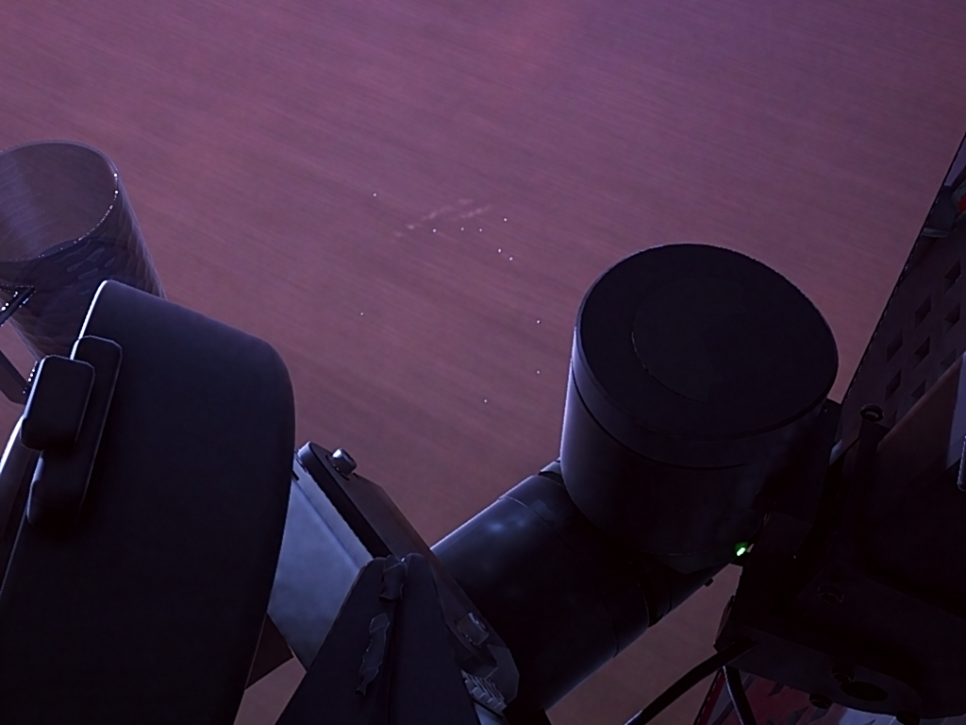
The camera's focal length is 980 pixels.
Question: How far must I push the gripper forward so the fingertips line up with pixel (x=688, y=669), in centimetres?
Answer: approximately 15.3 centimetres

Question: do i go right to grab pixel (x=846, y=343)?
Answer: yep

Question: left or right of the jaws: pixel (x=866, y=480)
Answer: right

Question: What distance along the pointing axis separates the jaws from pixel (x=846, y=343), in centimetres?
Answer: approximately 31.8 centimetres

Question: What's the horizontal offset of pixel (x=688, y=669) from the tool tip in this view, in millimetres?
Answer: right 95 millimetres

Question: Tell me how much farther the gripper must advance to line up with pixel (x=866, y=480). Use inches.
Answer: approximately 4.3 inches

